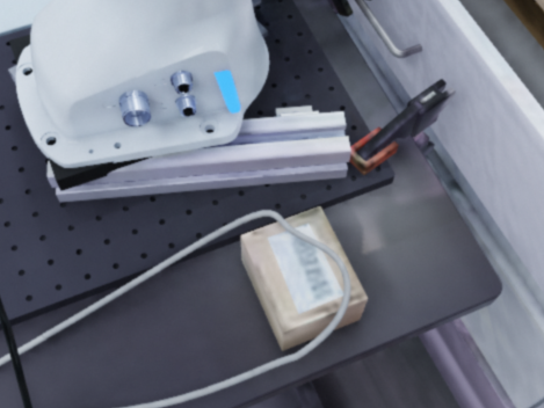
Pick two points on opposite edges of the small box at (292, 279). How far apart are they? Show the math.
Physical size ≈ 7.3 cm
Edge pixels: (257, 295), (335, 261)
Size in pixels = √((335 − 257)² + (295 − 261)²) = 85 px
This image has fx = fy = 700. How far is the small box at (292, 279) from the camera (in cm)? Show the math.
Depth = focal length × physical size ÷ size in pixels = 700 × 7.3 ÷ 85 = 60.1 cm
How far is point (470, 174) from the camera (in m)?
0.718
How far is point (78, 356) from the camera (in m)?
0.579
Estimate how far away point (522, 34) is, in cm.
77.5
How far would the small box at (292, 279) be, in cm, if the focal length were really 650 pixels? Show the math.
Depth = focal length × physical size ÷ size in pixels = 650 × 7.3 ÷ 85 = 55.8 cm
